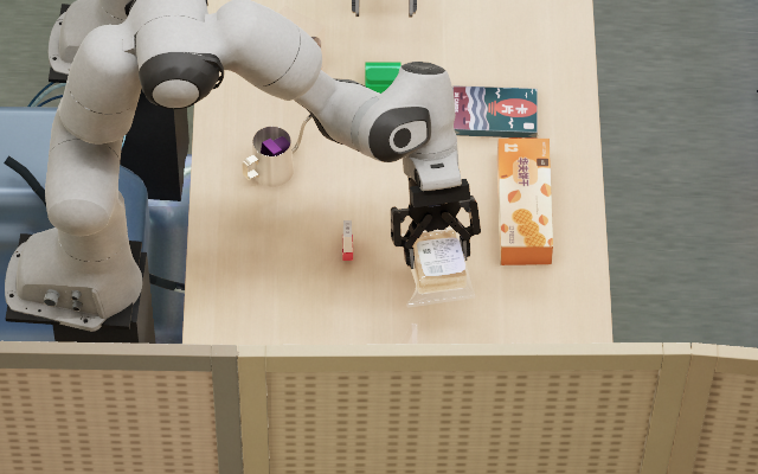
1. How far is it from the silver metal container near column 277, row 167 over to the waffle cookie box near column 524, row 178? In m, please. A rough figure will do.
Approximately 0.4 meters
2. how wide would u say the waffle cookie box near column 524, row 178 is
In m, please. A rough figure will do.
Approximately 0.1 meters
